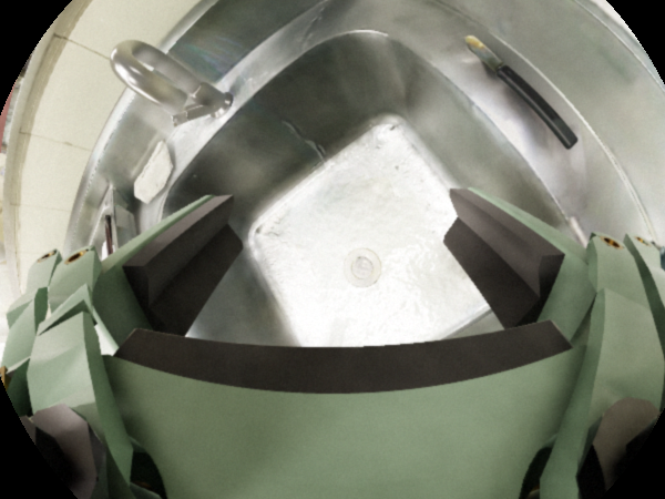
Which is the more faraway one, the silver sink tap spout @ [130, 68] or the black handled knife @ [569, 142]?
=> the black handled knife
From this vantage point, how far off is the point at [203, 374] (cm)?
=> about 2 cm
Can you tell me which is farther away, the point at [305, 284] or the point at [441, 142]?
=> the point at [305, 284]
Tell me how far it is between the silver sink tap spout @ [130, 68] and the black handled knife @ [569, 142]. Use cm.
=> about 43 cm
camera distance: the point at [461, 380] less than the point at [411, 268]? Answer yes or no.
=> yes
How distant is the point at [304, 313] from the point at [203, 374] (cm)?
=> about 56 cm
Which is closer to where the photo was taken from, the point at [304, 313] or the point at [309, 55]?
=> the point at [309, 55]
